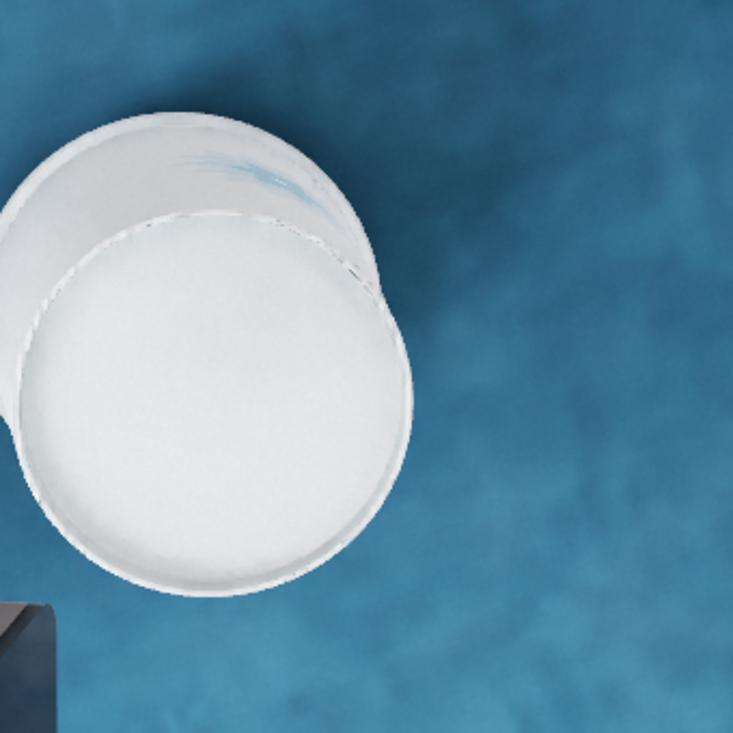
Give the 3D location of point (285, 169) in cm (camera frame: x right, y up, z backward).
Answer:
(-1.4, 3.4, -26.0)

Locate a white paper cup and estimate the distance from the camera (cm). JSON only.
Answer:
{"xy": [156, 386], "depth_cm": 20.5}

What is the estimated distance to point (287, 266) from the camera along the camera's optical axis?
20.5cm

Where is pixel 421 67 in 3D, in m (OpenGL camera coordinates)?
(0.010, 0.056, -0.286)

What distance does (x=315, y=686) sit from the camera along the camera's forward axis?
304 mm

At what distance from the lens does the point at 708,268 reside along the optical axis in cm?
30.2

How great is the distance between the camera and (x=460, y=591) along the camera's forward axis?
30.5cm

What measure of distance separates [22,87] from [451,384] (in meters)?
0.098

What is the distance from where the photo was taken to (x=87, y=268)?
200mm

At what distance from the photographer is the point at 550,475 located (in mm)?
304

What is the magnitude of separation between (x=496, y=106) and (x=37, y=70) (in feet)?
0.280

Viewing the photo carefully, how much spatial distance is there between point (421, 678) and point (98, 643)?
65mm

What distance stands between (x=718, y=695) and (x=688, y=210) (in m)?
0.104

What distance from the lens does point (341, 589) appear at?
0.988 feet

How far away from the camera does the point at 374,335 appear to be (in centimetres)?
20.9
